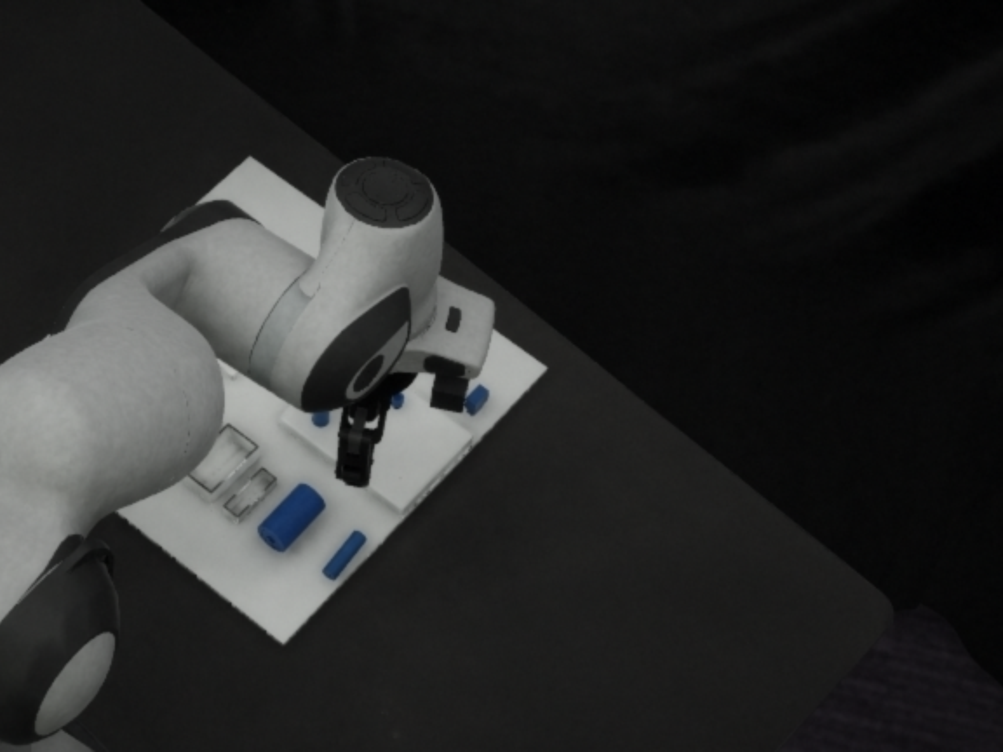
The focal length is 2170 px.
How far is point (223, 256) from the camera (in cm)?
149.2
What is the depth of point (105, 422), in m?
1.20
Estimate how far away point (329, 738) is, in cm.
188.4
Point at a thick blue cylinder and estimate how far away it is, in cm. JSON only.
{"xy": [302, 500], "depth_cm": 196.2}
